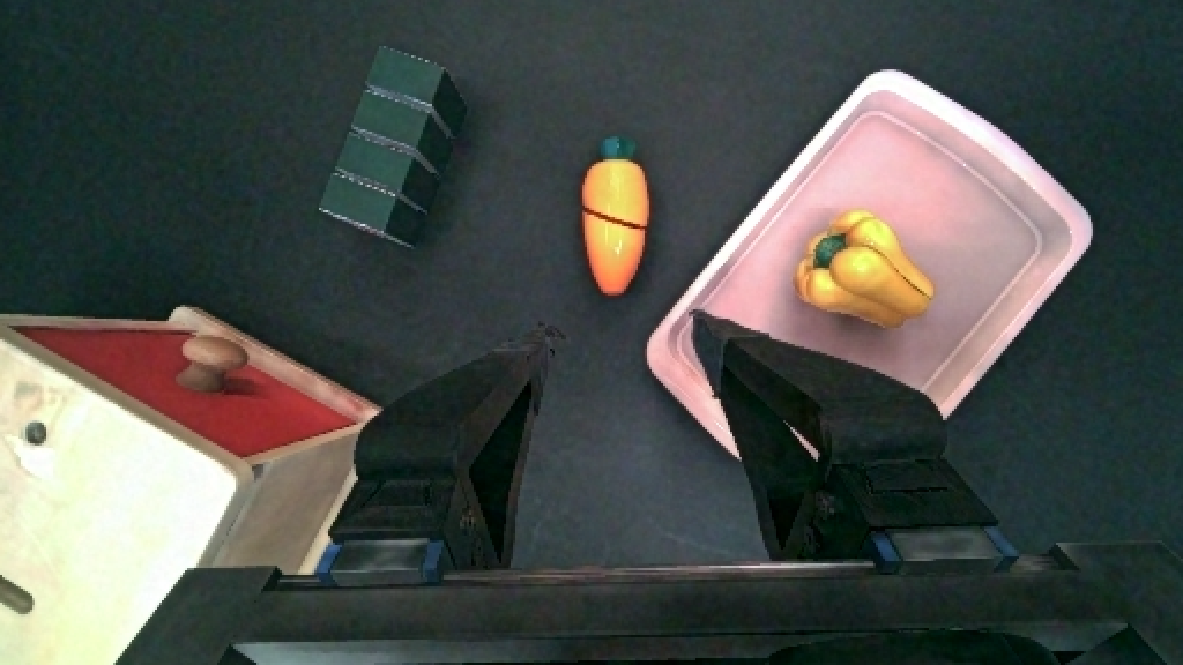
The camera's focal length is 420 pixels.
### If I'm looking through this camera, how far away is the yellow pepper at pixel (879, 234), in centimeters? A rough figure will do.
The depth is 19 cm.

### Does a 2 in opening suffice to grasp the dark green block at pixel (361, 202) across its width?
Yes

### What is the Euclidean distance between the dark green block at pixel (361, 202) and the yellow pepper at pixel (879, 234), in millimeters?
Just about 252 mm.

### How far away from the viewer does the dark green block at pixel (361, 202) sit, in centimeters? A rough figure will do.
I'd estimate 22 cm.

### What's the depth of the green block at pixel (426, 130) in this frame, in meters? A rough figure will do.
0.22 m from the camera.

